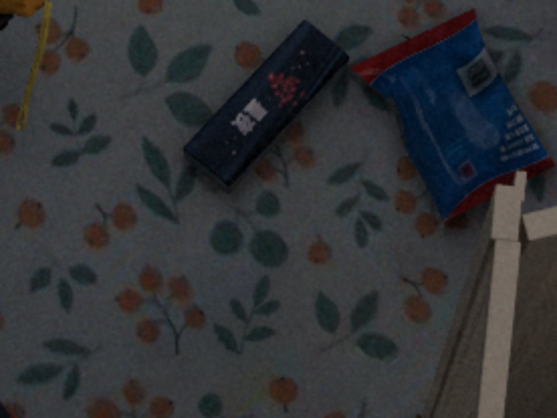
> Find the depth of the dark blue box located at column 239, row 142. Answer in feet. Tell me briefly.
Roughly 9.2 ft from the viewpoint.
> Find the depth of the point at column 61, row 416. Answer in feet. Tell me briefly.
Roughly 9.2 ft from the viewpoint.
> Find the depth of the point at column 449, row 209. Answer in feet. Tell me briefly.
Roughly 9.2 ft from the viewpoint.
> Find the depth of the point at column 430, row 63. Answer in feet. Tell me briefly.
Roughly 9.3 ft from the viewpoint.
> Find the depth of the point at column 547, row 380. Answer in feet. Tell me briefly.
Roughly 8.6 ft from the viewpoint.
> Find the depth of the point at column 398, row 352. Answer in feet. Tell me briefly.
Roughly 9.2 ft from the viewpoint.
> What's the depth to the point at column 23, row 396? Answer in feet. Answer in a sentence.
Its depth is about 9.2 ft.
> What depth would a depth sensor at the camera report for the point at column 144, row 134? Answer in feet. Tell me briefly.
9.4 ft or so.
